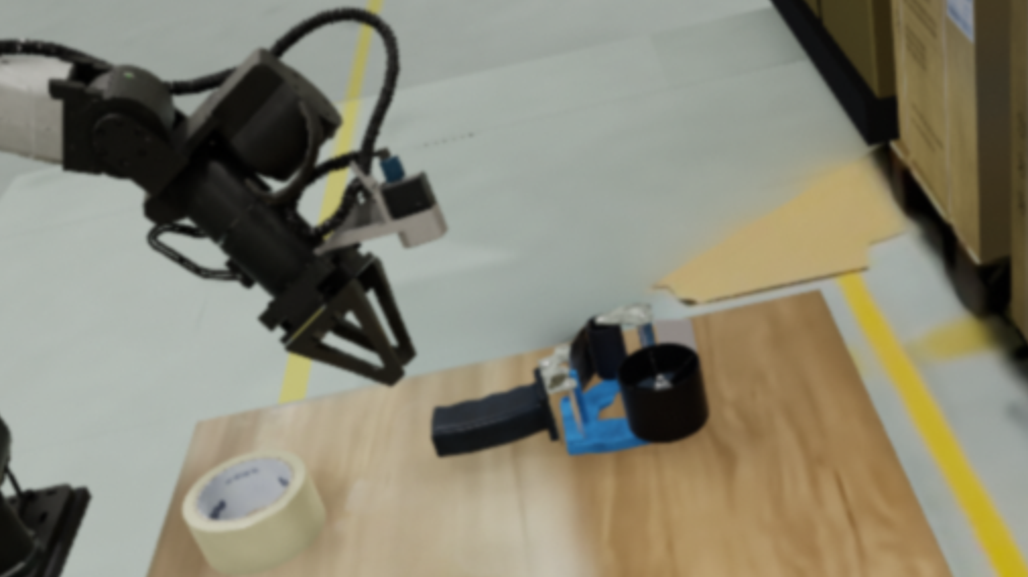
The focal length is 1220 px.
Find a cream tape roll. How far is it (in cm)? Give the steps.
Position in the image: (267, 486)
Edge pixels: (197, 541), (312, 484)
Span in the image = sqrt((312 - 197)^2 + (541 - 484)^2) = 128 px
Physical span: about 9.8 cm
Distance = focal length * physical span / span in the image = 1220 * 9.8 / 128 = 93.4 cm
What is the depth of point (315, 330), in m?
0.857
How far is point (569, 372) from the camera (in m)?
1.012
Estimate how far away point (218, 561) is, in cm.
96.9
